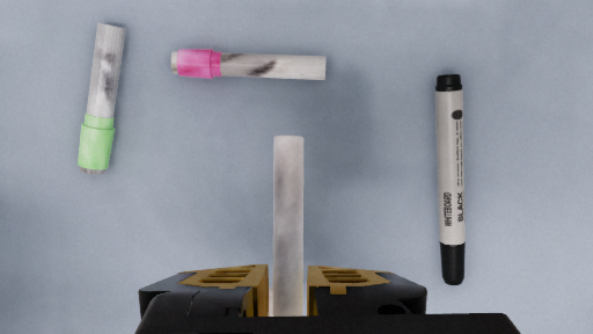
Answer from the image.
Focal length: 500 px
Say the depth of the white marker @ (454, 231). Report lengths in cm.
Estimated at 32.8 centimeters.

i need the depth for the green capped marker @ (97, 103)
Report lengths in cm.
It's about 31.8 centimeters away.

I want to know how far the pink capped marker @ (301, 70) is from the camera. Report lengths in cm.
The camera is 31.1 centimeters from the pink capped marker @ (301, 70).

